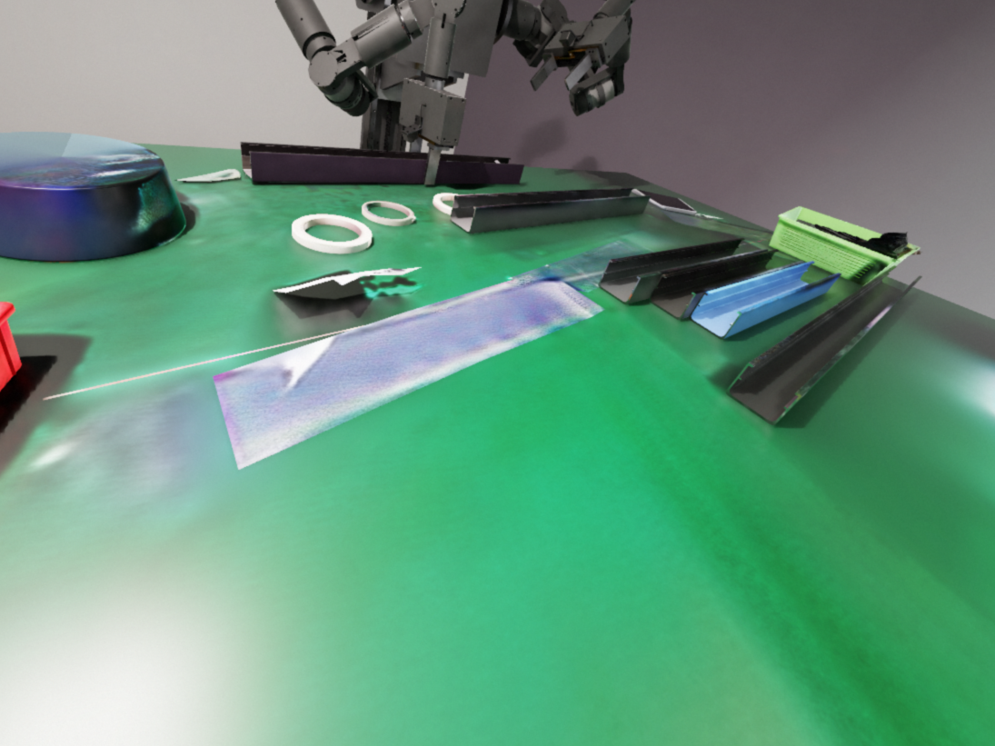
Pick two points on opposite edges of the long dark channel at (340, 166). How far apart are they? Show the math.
Actual size ≈ 33.3 cm
Edge pixels: (241, 161), (425, 172)
Size in the image = √((425 − 241)² + (172 − 161)²) = 184 px
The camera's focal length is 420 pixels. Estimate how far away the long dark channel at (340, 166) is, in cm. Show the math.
Distance from the camera = focal length × actual size / size in the image = 420 × 33.3 / 184 = 76.0 cm
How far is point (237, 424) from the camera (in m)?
0.32
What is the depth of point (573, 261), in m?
0.72
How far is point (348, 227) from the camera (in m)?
0.63
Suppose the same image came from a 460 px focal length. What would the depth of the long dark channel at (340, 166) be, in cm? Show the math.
Distance from the camera = focal length × actual size / size in the image = 460 × 33.3 / 184 = 83.2 cm
